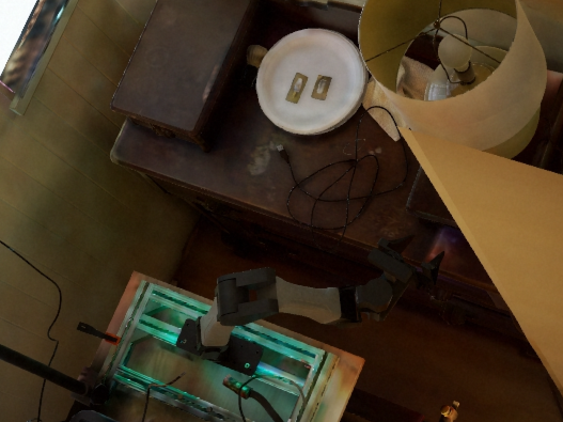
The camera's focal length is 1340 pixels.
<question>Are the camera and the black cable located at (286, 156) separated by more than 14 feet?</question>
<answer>No.</answer>
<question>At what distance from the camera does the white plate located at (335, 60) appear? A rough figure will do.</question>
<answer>10 feet or so.</answer>
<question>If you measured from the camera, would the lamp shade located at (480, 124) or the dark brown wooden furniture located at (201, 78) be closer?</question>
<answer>It looks like the lamp shade is nearer.</answer>
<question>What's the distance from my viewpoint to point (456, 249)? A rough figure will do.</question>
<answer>Estimated at 10 feet.</answer>
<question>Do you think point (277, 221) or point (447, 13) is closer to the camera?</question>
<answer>Closer: point (447, 13)</answer>
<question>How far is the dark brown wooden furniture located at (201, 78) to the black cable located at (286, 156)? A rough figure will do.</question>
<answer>The distance is about 1 foot.</answer>
